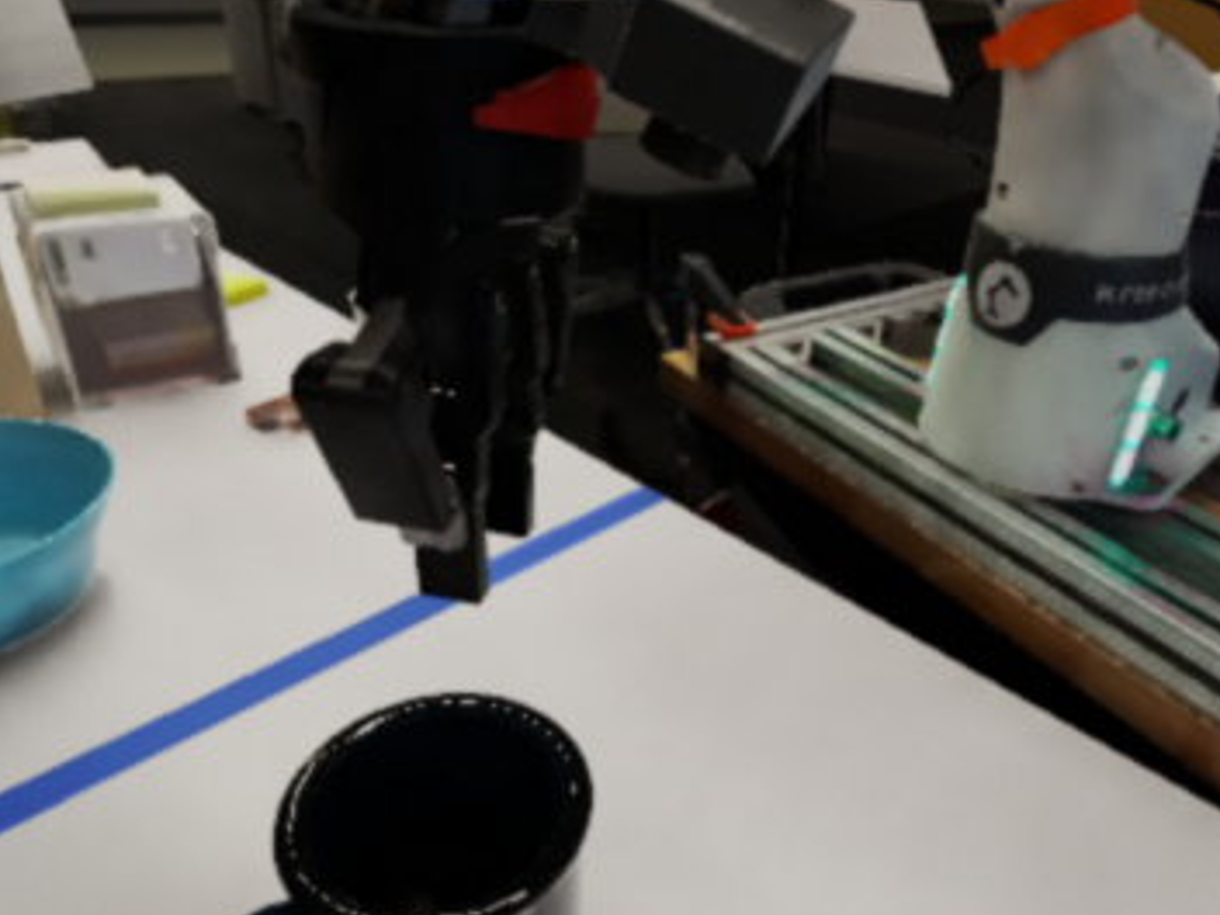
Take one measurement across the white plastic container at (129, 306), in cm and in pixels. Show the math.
Real size ≈ 14.5 cm
Edge pixels: (111, 212), (148, 398)
Apparent size = sqrt((148 - 111)^2 + (398 - 212)^2) = 190 px
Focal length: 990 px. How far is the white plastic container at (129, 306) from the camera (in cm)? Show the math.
Depth = focal length * real size / apparent size = 990 * 14.5 / 190 = 75.6 cm
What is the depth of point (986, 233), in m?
0.555
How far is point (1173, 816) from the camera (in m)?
0.468
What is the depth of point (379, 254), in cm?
24.9
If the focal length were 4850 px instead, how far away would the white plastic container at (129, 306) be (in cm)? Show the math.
Depth = focal length * real size / apparent size = 4850 * 14.5 / 190 = 370.1 cm
